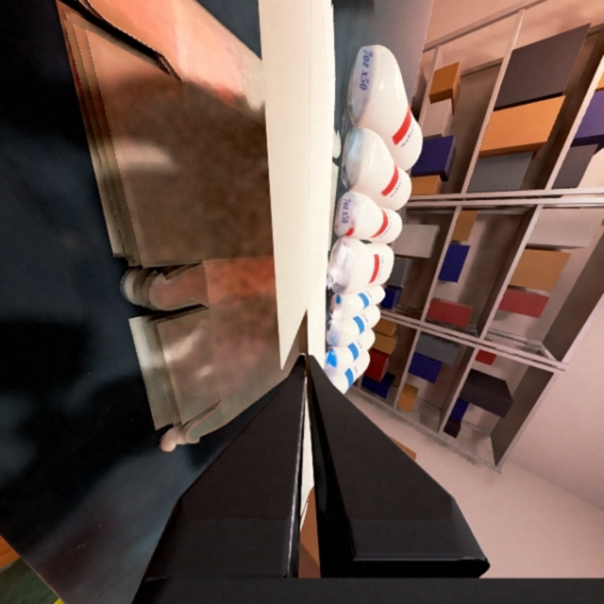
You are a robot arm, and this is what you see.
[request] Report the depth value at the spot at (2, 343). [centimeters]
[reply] 12.5
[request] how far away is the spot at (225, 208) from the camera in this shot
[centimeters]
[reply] 19.8
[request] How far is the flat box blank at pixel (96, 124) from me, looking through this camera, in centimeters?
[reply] 12.5
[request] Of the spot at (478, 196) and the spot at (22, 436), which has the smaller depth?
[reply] spot at (22, 436)
